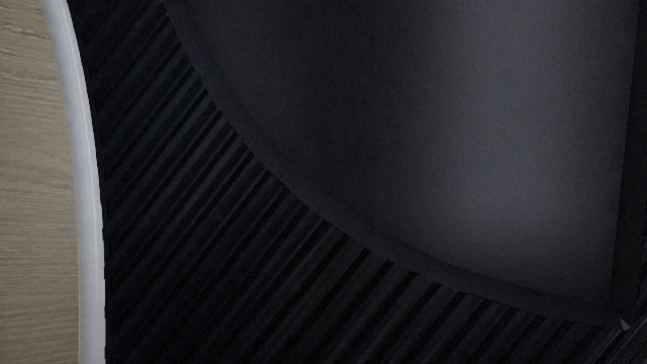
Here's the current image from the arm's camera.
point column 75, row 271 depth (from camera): 25.2 centimetres
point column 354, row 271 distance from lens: 4.2 centimetres
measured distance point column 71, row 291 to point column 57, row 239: 2.8 centimetres
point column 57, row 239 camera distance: 24.6 centimetres
